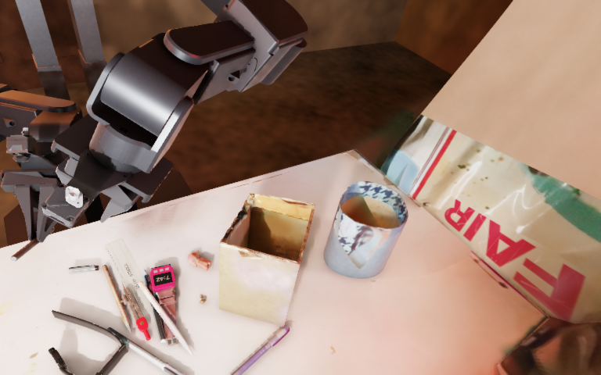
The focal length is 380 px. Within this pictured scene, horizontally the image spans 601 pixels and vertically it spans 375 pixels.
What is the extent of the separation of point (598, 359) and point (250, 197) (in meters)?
0.612

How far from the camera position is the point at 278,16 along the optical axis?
53.7 centimetres

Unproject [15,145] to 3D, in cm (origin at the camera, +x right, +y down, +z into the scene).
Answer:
(-37.3, -5.5, 49.3)

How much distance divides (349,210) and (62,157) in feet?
1.634

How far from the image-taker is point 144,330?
1.831 ft

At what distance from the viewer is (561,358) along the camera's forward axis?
0.608 m

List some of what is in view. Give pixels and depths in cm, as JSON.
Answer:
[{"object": "pink digital watch", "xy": [166, 273], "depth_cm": 62.3}, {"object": "clear plastic ruler", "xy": [122, 266], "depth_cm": 63.6}, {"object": "houndstooth cylinder", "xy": [348, 252], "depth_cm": 64.9}, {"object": "red topped drawing compass", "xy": [140, 321], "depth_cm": 56.6}, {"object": "purple pen", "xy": [257, 355], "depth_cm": 55.3}, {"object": "open box", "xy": [257, 292], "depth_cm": 55.3}]

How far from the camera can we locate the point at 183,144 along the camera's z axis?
6.866 ft

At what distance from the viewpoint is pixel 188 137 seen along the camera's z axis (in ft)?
7.045

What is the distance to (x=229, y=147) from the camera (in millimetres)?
2134

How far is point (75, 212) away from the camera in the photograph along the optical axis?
310 mm

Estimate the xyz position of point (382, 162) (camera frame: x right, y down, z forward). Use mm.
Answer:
(487, -151, 2249)

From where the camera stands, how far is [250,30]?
48.6 centimetres

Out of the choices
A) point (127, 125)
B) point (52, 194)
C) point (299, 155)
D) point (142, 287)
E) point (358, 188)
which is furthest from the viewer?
point (299, 155)

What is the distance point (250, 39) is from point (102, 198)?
116.6cm

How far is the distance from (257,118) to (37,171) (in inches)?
74.61

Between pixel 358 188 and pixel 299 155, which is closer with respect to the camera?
pixel 358 188

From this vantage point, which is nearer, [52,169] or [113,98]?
[113,98]
